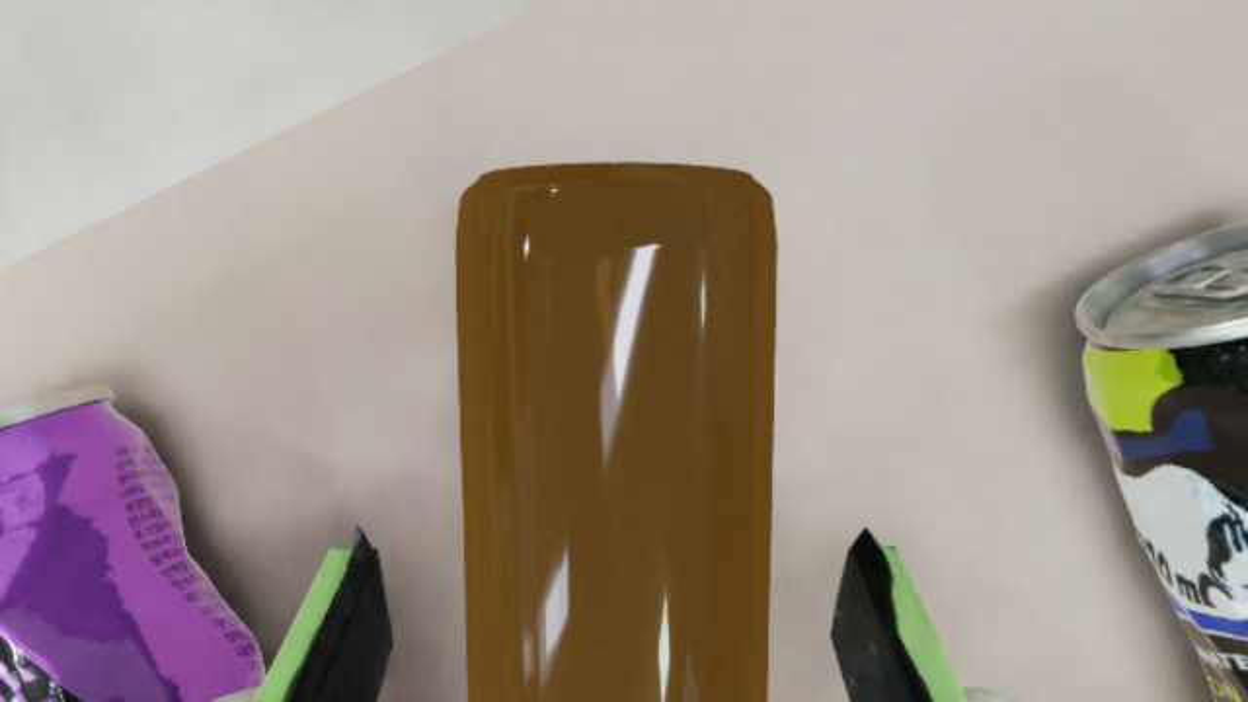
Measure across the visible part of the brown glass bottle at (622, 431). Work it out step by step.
Actual size ≈ 4.9 cm
Opposite edges: (460, 431), (774, 431)
Size in the image = 774 − 460 = 314 px
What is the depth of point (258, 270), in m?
0.155
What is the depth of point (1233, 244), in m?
0.147
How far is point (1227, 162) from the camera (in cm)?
15.3
